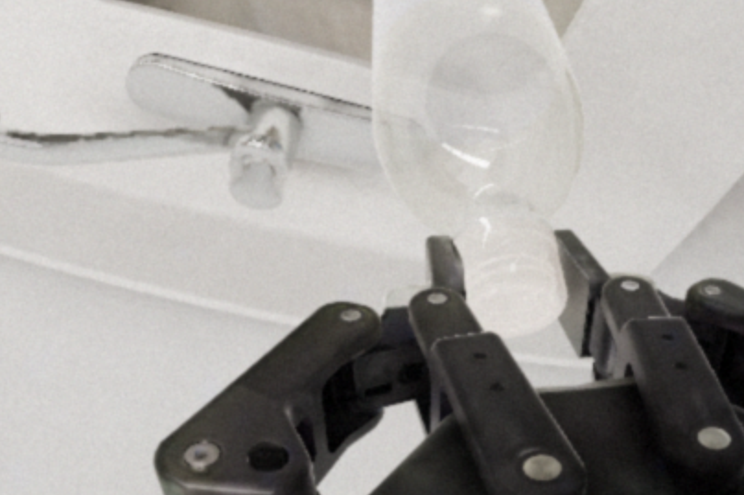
Measured only along the gripper's pointing direction, how far away from the fingertips is the faucet spout seen at x=69, y=151, in mm? Number only.
179

How much lateral travel brings the tool tip in line with the faucet spout seen at x=69, y=151, in mm?
233 left

how much to move the arm left or right and up or down so it lines up with the faucet base plate seen at x=151, y=83
In mm, please.
216 left and 16 up

